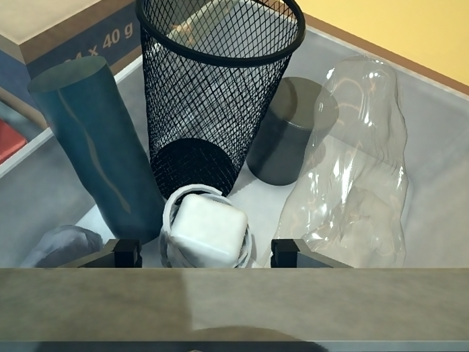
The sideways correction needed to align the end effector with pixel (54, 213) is 10 cm to the left.
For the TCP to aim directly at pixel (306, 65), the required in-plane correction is 9 cm to the right and 10 cm up.
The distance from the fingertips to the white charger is 1 cm.
